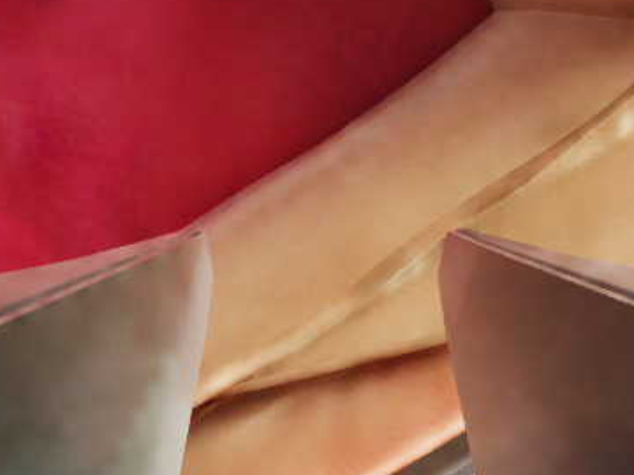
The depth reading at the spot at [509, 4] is 0.283 m.
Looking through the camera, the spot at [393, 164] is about 0.211 m away.
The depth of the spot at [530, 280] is 0.058 m.
